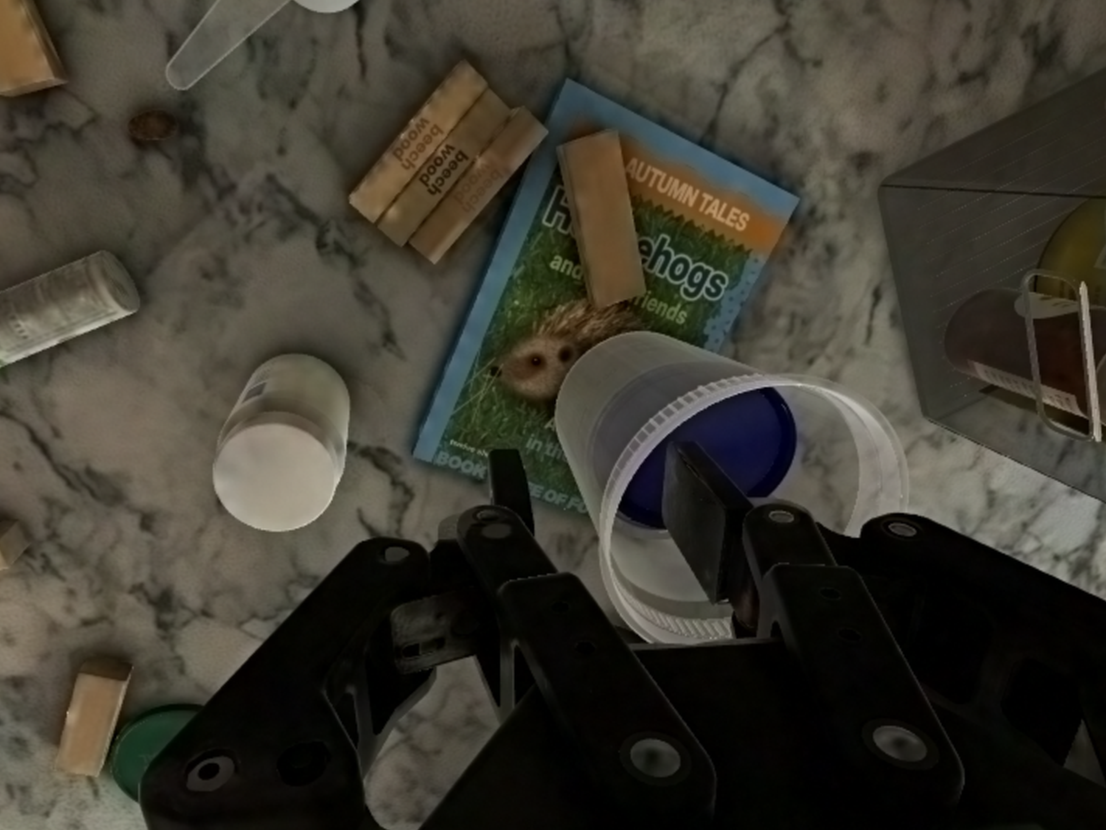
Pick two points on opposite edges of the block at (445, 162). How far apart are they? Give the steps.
Physical span: about 7.5 cm
Edge pixels: (386, 236), (500, 97)
Span in the image = sqrt((500 - 386)^2 + (236 - 97)^2) = 180 px
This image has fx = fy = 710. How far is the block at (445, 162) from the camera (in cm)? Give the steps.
Distance from the camera = focal length * physical span / span in the image = 710 * 7.5 / 180 = 29.6 cm
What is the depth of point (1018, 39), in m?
0.342
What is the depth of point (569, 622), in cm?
9.3
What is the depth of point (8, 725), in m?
0.414
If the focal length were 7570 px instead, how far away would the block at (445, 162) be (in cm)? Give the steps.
Distance from the camera = focal length * physical span / span in the image = 7570 * 7.5 / 180 = 315.4 cm
